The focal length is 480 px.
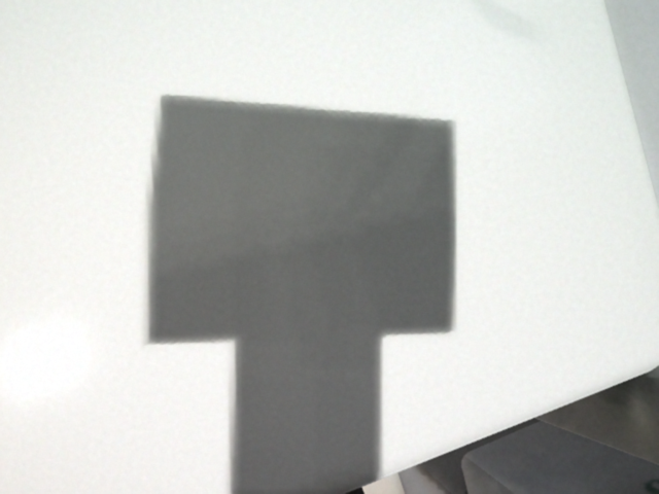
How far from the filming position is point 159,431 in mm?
63

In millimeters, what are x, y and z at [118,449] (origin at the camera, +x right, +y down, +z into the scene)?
(-27, 26, 62)

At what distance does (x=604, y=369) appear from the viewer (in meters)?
0.08

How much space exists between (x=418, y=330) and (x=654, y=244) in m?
0.05

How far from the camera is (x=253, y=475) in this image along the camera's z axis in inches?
2.61

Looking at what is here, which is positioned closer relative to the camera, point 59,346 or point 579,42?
point 59,346

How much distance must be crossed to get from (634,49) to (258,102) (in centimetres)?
16.2

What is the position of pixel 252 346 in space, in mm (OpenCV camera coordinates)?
(-11, 14, 68)

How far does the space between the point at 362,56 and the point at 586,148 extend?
4.4 cm

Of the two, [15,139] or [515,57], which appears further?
[515,57]

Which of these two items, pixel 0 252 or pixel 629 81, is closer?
pixel 0 252

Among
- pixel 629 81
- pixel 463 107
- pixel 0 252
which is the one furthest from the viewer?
pixel 629 81

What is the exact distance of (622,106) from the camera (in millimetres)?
90

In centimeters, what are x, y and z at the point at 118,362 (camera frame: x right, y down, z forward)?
(-2.8, 1.5, 6.3)

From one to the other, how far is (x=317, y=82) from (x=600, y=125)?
0.05 meters

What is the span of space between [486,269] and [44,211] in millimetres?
65

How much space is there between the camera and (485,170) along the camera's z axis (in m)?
0.08

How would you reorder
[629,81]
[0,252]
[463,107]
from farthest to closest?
1. [629,81]
2. [463,107]
3. [0,252]

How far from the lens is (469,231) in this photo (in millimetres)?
79

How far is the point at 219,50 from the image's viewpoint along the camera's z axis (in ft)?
0.23

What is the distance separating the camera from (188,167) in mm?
67

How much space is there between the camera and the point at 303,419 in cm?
6.9

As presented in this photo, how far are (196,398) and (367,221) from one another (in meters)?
0.04
